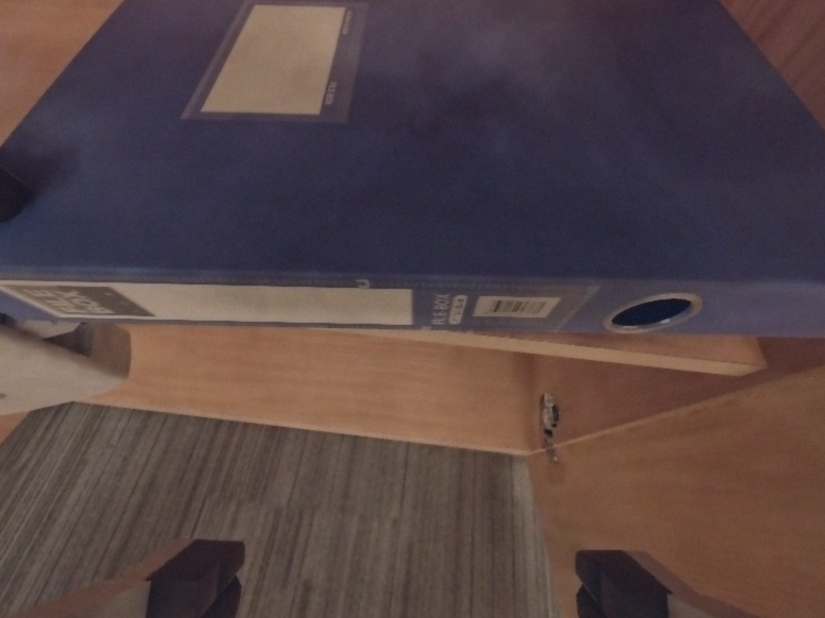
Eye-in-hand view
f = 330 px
Aligning with the surface at [628, 16]. Lateral correction? Vertical correction?
right: 0.110 metres, up: 0.225 metres
Suppose you drive the end effector forward by 0.02 metres. Would you still come up short of the surface at [628, 16]?
yes
What left/right and up/down correction puts the surface at [510, 80] dead ahead of the jaws?
right: 0.042 metres, up: 0.169 metres
To center the blue file box on the gripper's axis, what sideways and vertical motion is required?
right: 0.005 metres, up: 0.113 metres
Say whether the surface at [786, 560] is less than 0.1 metres from the pincer tips.
no
